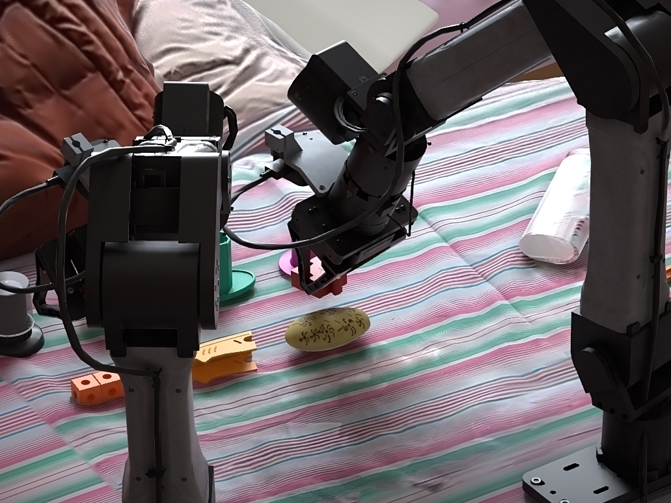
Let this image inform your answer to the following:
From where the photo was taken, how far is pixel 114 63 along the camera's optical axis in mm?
3146

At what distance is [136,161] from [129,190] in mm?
38

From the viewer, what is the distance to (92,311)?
2.243 m

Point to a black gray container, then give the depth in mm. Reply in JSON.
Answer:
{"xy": [8, 310], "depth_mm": 2849}

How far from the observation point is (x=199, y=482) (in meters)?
2.397

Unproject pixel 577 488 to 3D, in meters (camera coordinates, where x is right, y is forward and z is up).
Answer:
(0.201, 2.674, -0.196)

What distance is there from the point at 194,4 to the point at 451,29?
0.743m

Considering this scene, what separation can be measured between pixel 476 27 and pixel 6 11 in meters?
0.704

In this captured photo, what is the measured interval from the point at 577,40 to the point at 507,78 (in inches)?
4.75

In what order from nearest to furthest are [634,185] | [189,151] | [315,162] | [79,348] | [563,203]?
[79,348], [189,151], [634,185], [315,162], [563,203]

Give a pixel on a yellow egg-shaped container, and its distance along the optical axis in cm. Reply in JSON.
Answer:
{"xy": [321, 334], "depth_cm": 286.3}

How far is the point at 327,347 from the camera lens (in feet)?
9.408

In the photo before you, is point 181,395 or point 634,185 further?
point 634,185

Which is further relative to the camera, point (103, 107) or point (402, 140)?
point (103, 107)

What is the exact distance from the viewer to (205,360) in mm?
2824

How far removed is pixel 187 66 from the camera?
3271 millimetres

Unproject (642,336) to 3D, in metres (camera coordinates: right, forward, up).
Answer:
(0.249, 2.626, -0.069)

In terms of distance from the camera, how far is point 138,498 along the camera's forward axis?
7.844ft

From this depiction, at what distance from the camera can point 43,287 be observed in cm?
249.6
